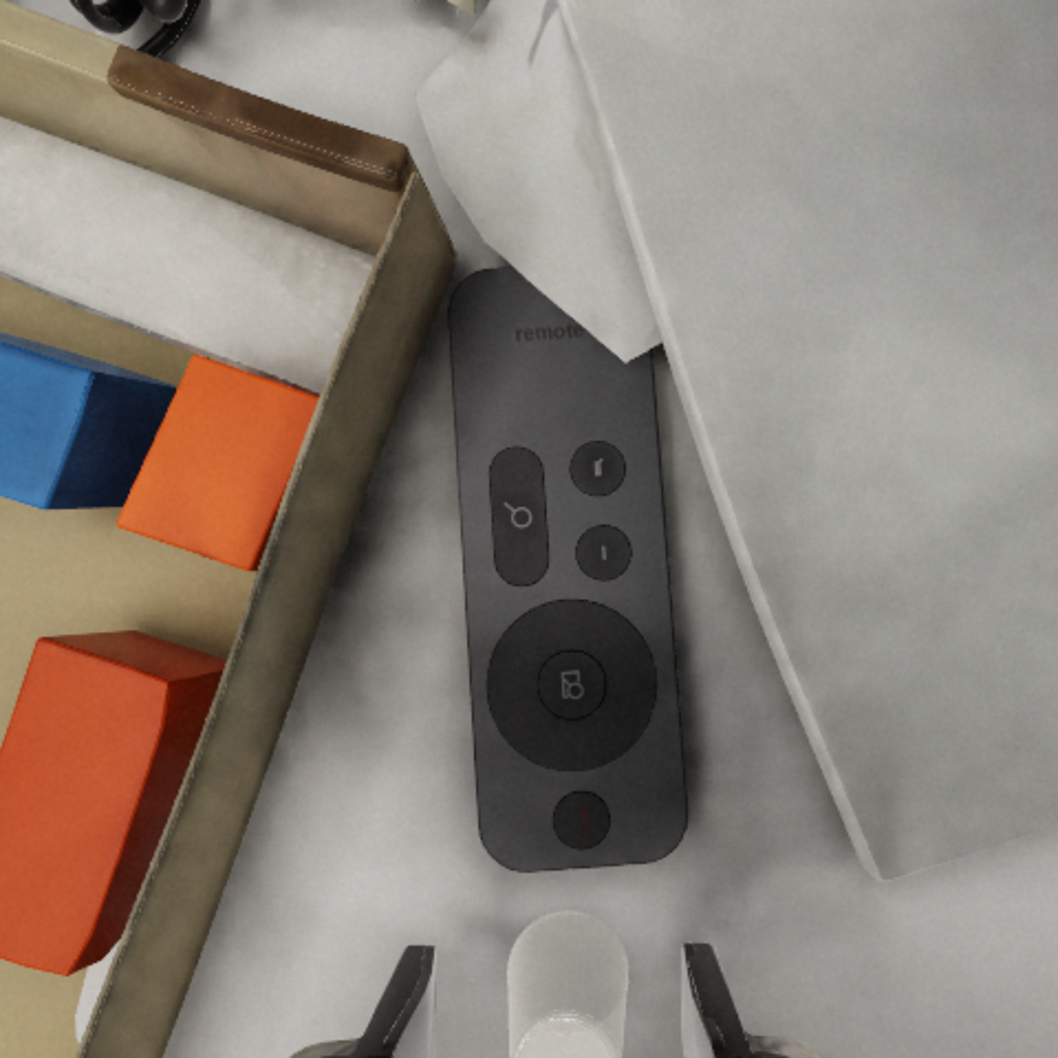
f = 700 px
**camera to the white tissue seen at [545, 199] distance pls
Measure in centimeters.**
About 16.5 centimeters

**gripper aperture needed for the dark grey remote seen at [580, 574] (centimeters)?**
About 4.8 centimeters

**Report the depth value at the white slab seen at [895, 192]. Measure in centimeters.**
About 16.1 centimeters

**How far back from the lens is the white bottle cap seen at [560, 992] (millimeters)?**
About 137 millimeters

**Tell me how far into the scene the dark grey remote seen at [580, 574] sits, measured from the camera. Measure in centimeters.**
About 16.3 centimeters

